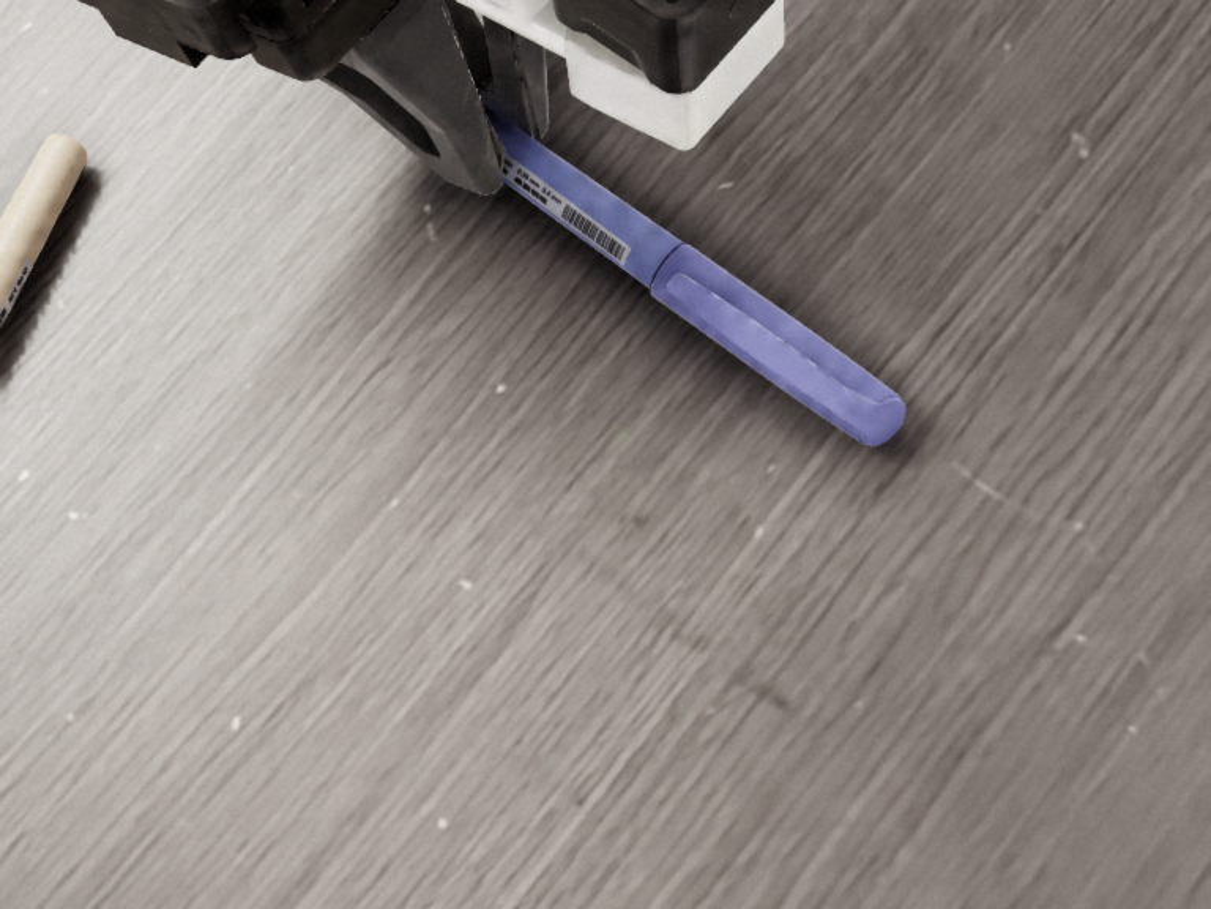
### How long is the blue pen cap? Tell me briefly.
The estimate for the length of the blue pen cap is 0.060 metres.

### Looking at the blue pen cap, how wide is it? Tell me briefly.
The breadth of the blue pen cap is about 0.013 metres.

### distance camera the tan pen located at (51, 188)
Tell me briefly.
The range from the camera to the tan pen located at (51, 188) is 0.632 metres.

